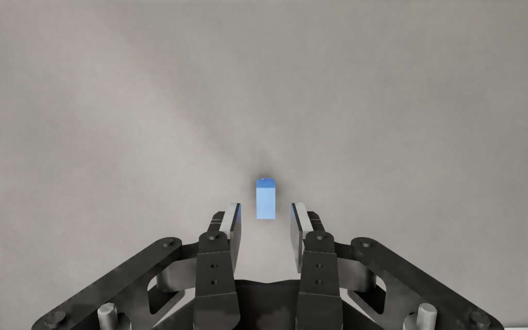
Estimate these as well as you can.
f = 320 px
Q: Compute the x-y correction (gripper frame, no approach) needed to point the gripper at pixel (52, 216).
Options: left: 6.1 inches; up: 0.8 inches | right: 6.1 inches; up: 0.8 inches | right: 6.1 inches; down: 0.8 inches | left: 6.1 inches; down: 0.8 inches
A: left: 6.1 inches; down: 0.8 inches
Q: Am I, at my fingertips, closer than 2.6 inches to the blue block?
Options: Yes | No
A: Yes
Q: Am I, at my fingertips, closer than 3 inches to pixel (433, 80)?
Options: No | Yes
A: No
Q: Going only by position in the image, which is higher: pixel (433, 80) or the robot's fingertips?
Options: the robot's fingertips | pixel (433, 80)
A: pixel (433, 80)
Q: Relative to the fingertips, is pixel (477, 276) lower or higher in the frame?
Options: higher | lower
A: lower
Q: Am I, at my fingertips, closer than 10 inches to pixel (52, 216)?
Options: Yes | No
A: Yes
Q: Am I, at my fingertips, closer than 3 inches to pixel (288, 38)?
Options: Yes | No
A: No
